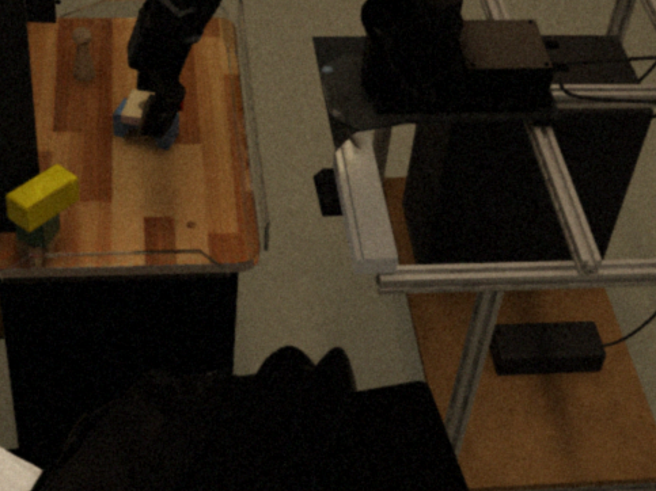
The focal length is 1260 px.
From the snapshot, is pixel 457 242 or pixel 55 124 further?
pixel 457 242

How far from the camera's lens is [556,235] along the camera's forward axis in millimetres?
1647

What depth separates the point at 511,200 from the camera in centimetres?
159.0

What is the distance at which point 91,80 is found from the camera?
1.351 m

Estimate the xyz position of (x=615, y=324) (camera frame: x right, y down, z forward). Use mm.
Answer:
(384, 106, 1670)

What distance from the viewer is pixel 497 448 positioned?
4.952 ft

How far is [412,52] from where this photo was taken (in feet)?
4.111

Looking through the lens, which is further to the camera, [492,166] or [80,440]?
[492,166]

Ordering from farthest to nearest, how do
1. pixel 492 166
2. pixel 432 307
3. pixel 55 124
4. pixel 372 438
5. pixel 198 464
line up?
1. pixel 432 307
2. pixel 492 166
3. pixel 55 124
4. pixel 372 438
5. pixel 198 464

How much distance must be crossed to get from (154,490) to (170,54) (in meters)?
0.369

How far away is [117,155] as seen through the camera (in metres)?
1.270

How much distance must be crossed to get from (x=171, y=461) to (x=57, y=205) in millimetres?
257

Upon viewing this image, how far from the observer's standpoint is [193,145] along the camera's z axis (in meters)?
1.291

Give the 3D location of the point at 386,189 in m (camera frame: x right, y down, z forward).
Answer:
(0.085, -0.082, 1.819)

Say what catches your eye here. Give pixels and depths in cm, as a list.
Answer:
- yellow block (60,193): 111.0 cm

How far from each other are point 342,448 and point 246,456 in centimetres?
9.6

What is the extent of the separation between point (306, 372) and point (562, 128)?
0.551 metres

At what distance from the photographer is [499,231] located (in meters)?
1.628
